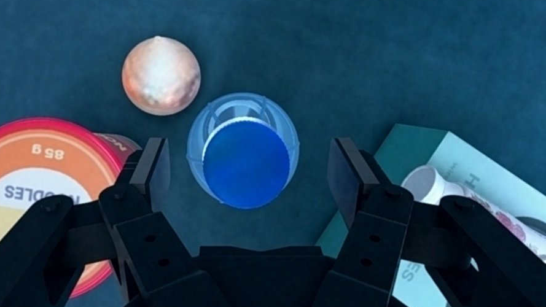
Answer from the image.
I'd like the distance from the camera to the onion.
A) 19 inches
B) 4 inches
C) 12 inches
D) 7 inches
C
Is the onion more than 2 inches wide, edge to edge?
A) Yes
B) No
A
